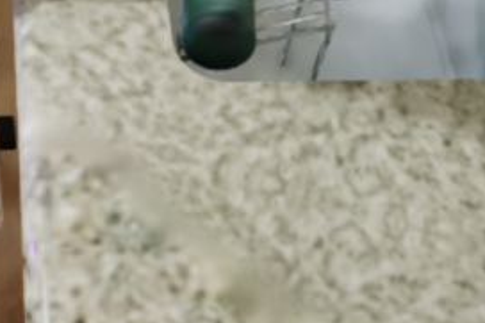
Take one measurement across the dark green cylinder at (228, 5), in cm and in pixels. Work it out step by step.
True span ≈ 5.0 cm
Endpoints: (182, 5), (254, 6)
Span in pixels = √((254 − 182)² + (6 − 5)²) = 72 px
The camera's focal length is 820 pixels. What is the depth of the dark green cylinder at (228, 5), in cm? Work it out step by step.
Distance from the camera = focal length × true span / span in pixels = 820 × 5.0 / 72 = 56.9 cm
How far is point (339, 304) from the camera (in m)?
0.500
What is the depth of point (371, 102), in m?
0.566
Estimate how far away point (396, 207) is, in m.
0.535
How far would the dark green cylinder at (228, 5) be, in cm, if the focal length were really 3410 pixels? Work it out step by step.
Distance from the camera = focal length × true span / span in pixels = 3410 × 5.0 / 72 = 236.8 cm
